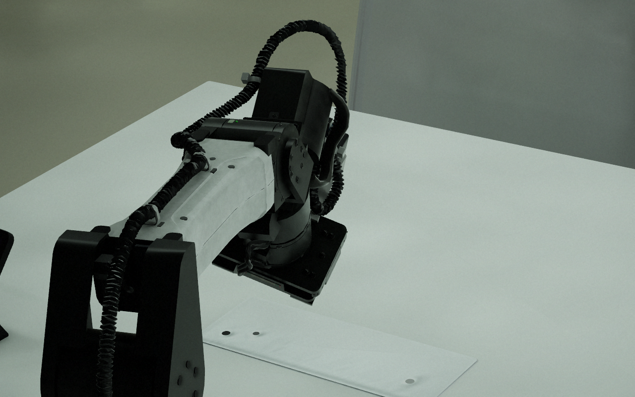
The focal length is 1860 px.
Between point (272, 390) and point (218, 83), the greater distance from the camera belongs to point (218, 83).
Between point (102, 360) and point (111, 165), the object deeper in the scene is point (111, 165).
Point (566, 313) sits 2.04m from the camera.
